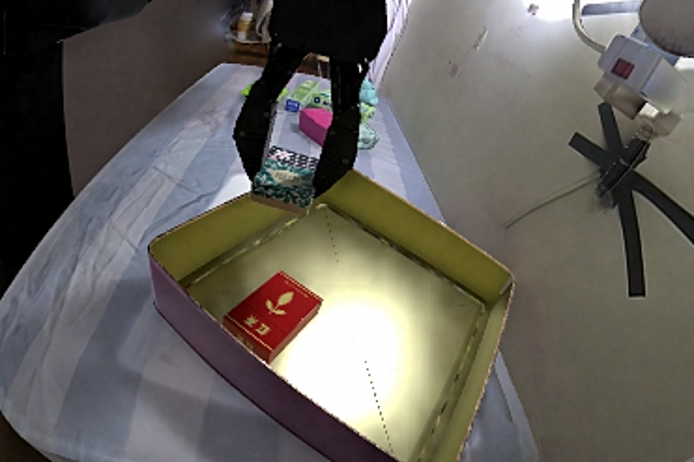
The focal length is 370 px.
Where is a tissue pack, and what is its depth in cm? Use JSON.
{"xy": [296, 171], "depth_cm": 32.1}
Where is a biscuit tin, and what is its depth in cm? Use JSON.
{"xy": [367, 337], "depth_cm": 36.7}
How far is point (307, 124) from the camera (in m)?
0.66
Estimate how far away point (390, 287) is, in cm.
43.5
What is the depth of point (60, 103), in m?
0.47
